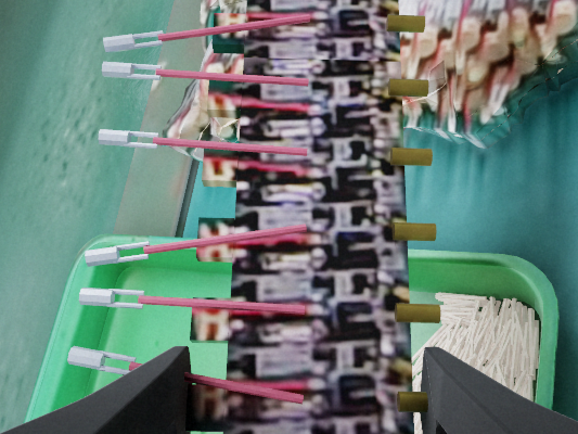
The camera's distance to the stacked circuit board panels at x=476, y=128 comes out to nine inches.
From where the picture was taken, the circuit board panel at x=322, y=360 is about five inches away.
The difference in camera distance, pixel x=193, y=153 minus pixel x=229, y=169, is seven inches.
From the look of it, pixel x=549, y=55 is eight inches from the camera.
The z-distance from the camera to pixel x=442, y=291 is nine inches.
